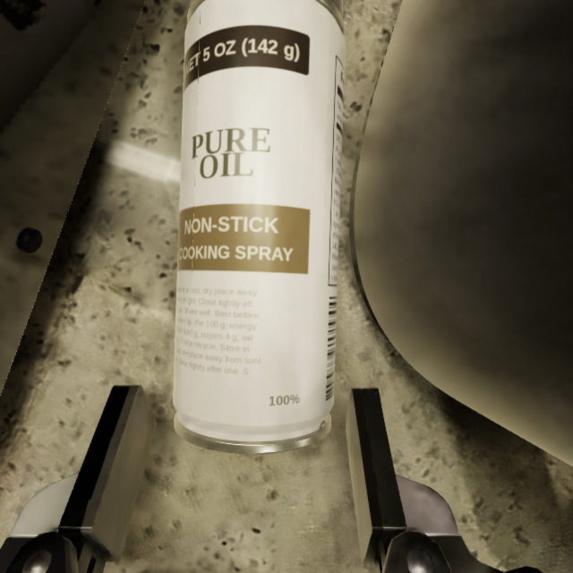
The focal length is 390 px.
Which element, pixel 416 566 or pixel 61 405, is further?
pixel 61 405

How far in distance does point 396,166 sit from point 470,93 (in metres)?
0.035

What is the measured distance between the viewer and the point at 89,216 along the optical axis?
0.499 ft

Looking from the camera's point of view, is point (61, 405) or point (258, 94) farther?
point (61, 405)

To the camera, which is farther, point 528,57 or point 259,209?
point 259,209

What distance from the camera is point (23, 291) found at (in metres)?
0.120

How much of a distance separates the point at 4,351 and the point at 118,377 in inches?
1.64

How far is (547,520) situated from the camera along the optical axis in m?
0.162

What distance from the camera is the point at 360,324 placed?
0.517ft

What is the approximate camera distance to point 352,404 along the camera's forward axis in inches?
4.28

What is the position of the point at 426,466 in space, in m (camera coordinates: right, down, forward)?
(0.057, 0.073, 0.159)

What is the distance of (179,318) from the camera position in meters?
0.116

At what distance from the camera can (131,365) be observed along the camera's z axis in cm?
15.3

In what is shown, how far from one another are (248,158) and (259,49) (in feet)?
0.094

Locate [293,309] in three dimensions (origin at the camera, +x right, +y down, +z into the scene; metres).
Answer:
(0.002, 0.006, 0.106)

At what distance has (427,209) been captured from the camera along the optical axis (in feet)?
0.271

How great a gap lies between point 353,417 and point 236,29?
0.109 meters

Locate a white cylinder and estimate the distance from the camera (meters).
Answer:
(235, 95), 0.104 meters
